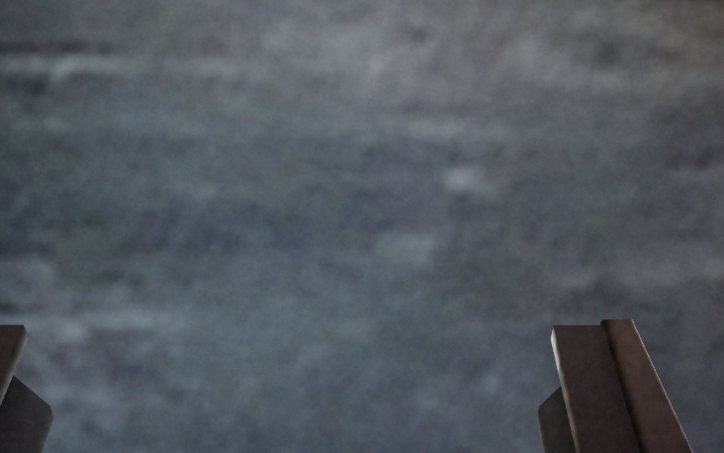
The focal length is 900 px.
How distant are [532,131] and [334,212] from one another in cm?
6.1

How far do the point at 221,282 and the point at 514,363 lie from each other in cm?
8.7

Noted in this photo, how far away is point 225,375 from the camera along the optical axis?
0.25 metres

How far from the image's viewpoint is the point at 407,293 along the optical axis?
256 mm

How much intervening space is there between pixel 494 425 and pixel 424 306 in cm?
4.0

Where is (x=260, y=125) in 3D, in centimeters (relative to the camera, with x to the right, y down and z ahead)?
(-2.9, -2.9, 25.4)

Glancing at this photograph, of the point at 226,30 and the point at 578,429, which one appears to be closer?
the point at 578,429

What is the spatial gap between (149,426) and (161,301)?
0.04 meters

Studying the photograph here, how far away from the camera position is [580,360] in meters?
0.13

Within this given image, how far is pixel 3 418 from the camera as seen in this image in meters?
0.14

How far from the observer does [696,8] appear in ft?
0.86

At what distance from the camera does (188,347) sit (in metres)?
0.25

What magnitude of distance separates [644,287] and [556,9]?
84 millimetres

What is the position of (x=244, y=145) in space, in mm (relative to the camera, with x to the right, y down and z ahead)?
(-33, -23, 254)

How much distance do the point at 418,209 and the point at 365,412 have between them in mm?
60

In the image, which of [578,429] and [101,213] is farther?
[101,213]

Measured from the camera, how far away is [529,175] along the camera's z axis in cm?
25.8

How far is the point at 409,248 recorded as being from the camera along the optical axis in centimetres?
25.6

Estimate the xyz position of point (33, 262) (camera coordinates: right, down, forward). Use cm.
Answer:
(-9.1, 1.0, 25.1)

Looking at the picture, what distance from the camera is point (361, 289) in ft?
0.84
